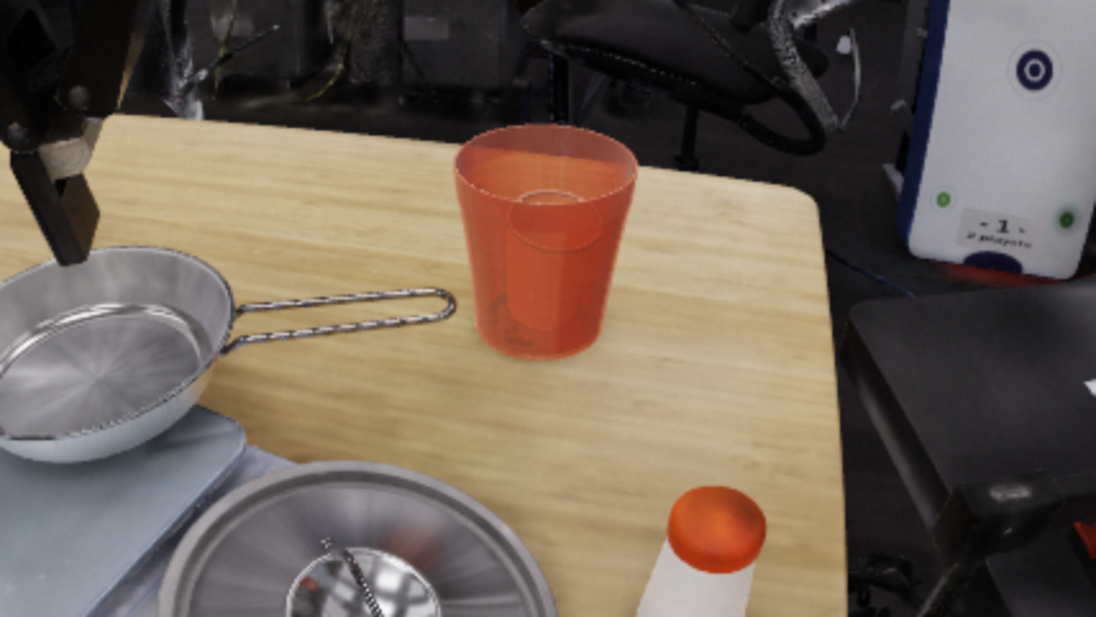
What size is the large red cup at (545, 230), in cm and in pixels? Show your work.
Physical size: about 10.4 cm
Endpoints: (545, 125), (545, 360)
Size in the image = 360 - 125 = 235 px
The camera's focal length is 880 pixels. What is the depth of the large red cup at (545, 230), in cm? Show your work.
Depth = focal length * physical size / size in the image = 880 * 10.4 / 235 = 38.9 cm
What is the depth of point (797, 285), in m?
0.424
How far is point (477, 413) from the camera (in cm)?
34.9
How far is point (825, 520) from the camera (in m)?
0.295
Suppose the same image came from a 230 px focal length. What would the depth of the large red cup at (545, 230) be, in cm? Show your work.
Depth = focal length * physical size / size in the image = 230 * 10.4 / 235 = 10.2 cm
